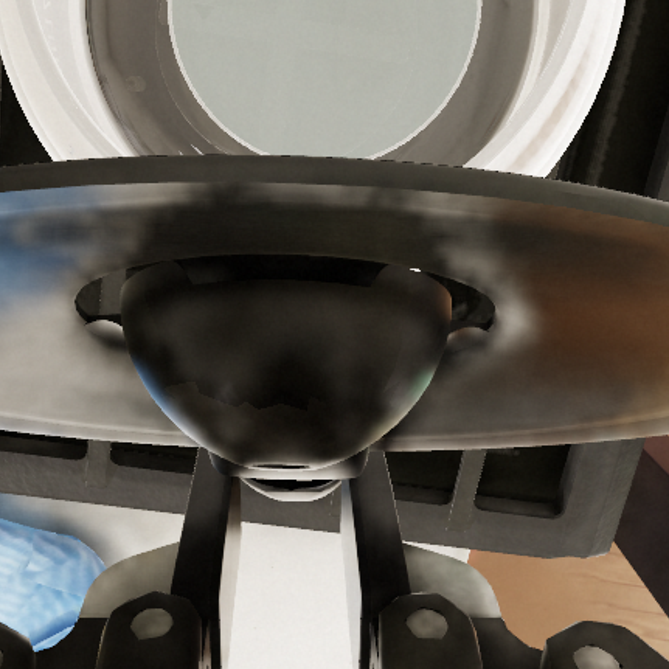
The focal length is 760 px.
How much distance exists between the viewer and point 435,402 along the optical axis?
0.09m

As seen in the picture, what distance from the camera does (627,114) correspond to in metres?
0.31

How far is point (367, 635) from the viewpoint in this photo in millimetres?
104

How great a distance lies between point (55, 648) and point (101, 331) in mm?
47

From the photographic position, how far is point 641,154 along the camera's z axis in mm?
313

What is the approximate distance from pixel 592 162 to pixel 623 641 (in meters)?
0.26

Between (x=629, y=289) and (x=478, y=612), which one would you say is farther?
(x=478, y=612)

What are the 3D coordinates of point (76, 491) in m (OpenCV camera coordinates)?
(-0.108, 0.065, 0.313)

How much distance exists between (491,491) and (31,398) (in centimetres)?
30.1

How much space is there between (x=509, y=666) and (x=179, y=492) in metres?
0.24

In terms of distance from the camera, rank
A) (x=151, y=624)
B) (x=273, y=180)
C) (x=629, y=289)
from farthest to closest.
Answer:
(x=151, y=624), (x=629, y=289), (x=273, y=180)

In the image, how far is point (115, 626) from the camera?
3.58 inches

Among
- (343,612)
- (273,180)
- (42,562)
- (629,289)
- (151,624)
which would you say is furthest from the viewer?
(343,612)

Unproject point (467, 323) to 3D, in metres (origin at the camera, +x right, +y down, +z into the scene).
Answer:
(0.012, -0.001, 0.072)

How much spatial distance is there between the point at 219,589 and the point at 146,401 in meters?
0.03

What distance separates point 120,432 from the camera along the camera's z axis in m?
0.10

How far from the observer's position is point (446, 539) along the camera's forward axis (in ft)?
1.09

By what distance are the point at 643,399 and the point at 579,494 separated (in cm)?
26.8

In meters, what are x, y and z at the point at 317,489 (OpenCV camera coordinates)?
(-0.004, 0.035, 0.172)

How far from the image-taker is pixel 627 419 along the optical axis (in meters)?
0.09

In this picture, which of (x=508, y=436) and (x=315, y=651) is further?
(x=315, y=651)

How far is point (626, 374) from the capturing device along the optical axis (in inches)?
2.89

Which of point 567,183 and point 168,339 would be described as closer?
point 567,183
